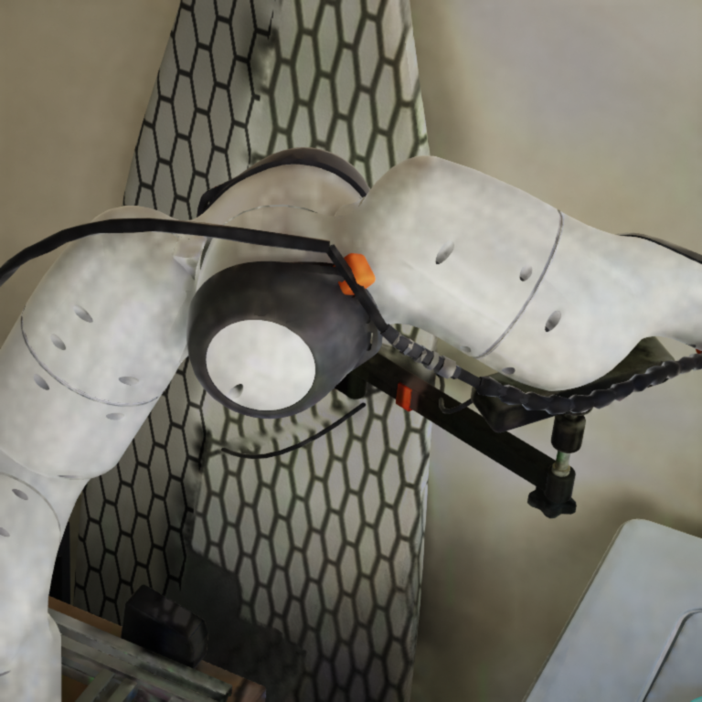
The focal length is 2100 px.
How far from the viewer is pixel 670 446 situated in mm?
1927

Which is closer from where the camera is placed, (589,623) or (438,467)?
(589,623)

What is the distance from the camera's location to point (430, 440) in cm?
196.3

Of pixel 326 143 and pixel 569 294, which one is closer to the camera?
pixel 569 294

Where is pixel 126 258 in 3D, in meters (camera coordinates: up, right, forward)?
(0.059, -0.144, 1.345)

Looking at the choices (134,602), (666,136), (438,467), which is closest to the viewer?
(666,136)

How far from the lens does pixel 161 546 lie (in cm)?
214.8

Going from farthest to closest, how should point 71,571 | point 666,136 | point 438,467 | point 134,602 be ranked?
point 71,571, point 438,467, point 134,602, point 666,136

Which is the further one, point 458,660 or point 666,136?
point 458,660

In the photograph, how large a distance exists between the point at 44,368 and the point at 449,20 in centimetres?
57.9

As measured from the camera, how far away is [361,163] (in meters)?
1.836

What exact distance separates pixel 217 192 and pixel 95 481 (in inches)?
30.79

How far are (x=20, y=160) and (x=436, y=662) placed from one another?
674mm

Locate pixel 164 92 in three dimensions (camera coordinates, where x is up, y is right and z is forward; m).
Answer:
(0.232, -0.168, 1.892)

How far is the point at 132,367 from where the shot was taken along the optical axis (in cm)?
137.5

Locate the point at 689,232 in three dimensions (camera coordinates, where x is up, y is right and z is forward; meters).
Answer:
(0.101, 0.290, 1.800)

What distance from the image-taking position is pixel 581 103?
1780 mm

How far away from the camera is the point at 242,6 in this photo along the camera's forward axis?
1.816 metres

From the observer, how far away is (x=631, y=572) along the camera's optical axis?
6.076ft

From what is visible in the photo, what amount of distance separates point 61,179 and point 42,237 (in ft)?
0.262

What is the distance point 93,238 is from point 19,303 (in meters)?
0.860

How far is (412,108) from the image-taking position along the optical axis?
5.890 ft

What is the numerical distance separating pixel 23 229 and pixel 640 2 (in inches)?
28.83
